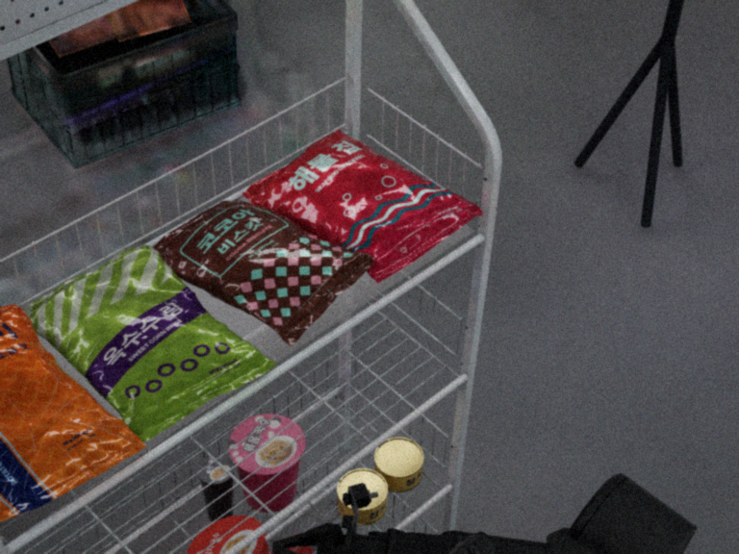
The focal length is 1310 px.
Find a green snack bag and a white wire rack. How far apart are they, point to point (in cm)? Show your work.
Green snack bag: at (160, 317), depth ≈ 144.5 cm
White wire rack: at (338, 314), depth ≈ 150.8 cm
Difference in the image plane ≈ 18.8 cm
Depth difference = 150.8 - 144.5 = 6.3 cm
Total distance = sqrt(difference in the image plane^2 + depth difference^2) = sqrt(18.8^2 + 6.3^2) = 19.8 cm
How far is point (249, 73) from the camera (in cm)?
319.2
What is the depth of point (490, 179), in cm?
155.8
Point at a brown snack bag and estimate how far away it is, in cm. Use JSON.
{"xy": [222, 263], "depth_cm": 149.5}
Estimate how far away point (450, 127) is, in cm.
312.1
